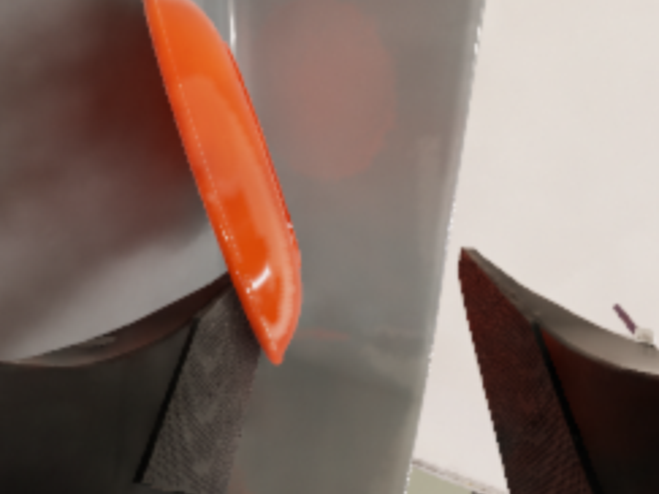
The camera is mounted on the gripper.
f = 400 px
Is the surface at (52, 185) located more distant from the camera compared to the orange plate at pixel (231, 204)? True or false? true
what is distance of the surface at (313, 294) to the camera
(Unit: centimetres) 31.5 centimetres
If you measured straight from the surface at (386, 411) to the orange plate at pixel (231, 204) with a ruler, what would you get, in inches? 8.6 inches
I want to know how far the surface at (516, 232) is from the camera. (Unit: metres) 0.631 metres
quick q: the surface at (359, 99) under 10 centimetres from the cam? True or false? false
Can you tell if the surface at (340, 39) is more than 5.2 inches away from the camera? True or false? true
